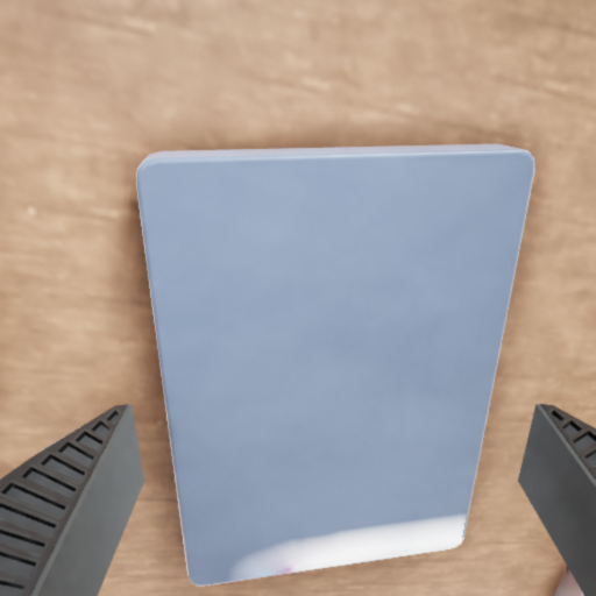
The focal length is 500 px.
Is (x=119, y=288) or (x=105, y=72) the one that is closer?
(x=105, y=72)

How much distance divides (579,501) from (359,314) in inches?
2.72

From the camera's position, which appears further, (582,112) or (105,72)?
(582,112)

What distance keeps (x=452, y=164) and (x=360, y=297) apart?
0.043 meters

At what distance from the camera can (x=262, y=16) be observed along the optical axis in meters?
0.121

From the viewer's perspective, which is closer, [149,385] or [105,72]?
[105,72]

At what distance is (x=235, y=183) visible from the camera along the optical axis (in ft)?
0.402

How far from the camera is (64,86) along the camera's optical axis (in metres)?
0.120

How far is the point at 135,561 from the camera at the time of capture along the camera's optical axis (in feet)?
0.611

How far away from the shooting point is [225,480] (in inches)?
6.30

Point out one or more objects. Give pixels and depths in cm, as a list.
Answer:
- blue-grey rectangular slab (338,264): 13.6 cm

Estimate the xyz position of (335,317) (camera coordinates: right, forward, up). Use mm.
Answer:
(11, 142, -5)

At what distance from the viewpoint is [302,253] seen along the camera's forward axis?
0.133 metres

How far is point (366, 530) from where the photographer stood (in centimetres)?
18.0

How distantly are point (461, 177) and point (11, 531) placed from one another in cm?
13.0

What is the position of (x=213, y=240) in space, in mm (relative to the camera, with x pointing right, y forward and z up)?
(-22, 127, 15)

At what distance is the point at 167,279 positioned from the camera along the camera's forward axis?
13.0cm

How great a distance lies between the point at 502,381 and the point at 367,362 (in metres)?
0.061
